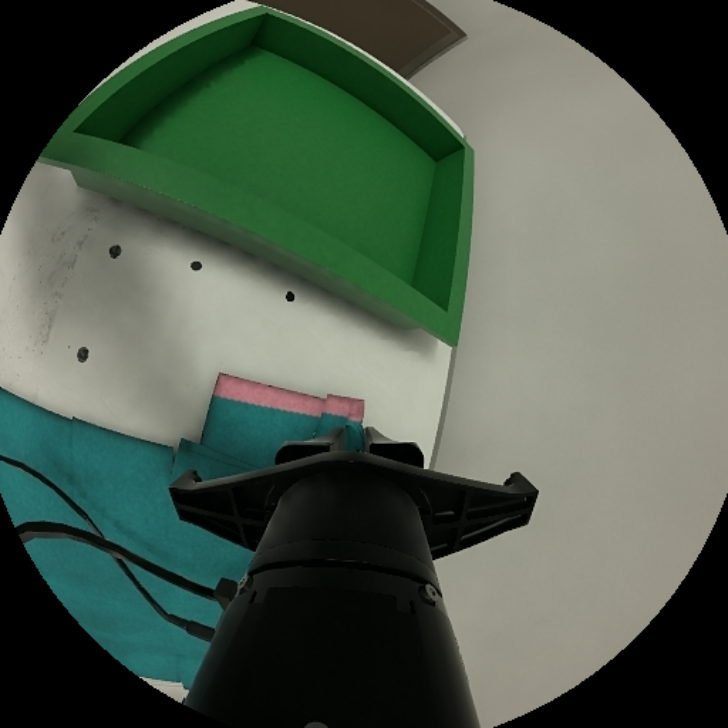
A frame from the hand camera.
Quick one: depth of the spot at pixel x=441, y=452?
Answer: About 29.8 cm
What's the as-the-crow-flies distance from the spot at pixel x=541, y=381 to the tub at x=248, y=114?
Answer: About 38.0 cm
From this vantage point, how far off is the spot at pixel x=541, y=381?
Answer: About 22.3 cm
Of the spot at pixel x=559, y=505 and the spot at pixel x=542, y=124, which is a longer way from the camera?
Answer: The spot at pixel x=542, y=124
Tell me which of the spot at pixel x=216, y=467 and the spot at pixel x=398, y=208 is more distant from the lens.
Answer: The spot at pixel x=398, y=208
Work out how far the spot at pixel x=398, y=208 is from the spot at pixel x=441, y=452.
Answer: About 28.4 cm
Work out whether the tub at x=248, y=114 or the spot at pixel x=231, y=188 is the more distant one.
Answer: The tub at x=248, y=114
